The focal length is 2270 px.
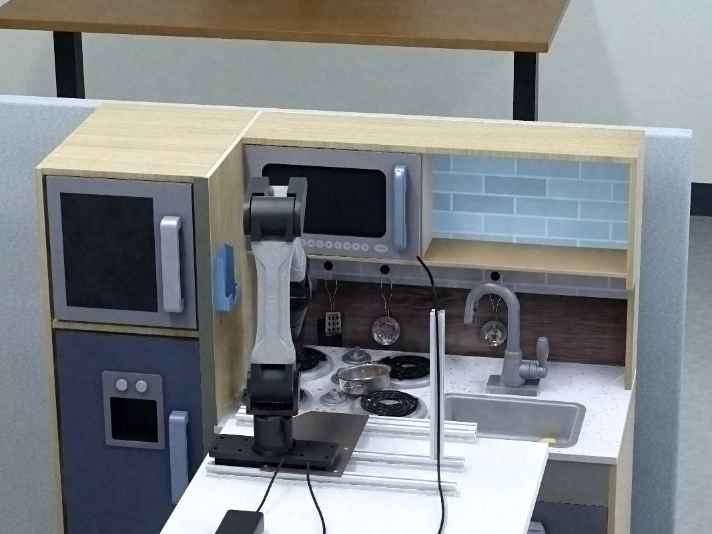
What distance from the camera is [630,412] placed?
4049mm

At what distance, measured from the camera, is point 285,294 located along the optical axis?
3.533 m

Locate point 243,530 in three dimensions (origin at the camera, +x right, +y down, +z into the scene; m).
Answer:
(-0.166, 0.390, 3.352)

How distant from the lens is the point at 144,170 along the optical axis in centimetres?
377.4

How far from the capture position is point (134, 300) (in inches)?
151.18

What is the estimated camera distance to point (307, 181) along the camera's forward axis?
3.953m

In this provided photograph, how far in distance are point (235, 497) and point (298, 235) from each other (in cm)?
42.0

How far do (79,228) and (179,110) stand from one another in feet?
1.257

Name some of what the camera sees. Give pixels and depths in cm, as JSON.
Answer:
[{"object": "silver metal pot", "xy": [369, 378], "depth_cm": 396.6}, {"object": "tap spout", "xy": [475, 292], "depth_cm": 397.8}, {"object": "round hanging utensil", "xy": [390, 321], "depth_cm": 416.6}, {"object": "freezer door", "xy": [105, 227], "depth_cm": 380.3}]

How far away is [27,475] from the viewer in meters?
4.548

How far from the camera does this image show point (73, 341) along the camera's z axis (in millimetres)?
3891

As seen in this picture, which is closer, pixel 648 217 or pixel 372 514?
pixel 372 514

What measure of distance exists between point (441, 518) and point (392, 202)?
2.249 feet

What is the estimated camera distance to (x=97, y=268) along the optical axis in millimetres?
3833

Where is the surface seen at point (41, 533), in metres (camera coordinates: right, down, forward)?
(-0.636, 0.539, 4.590)

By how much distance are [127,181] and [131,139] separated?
0.183m
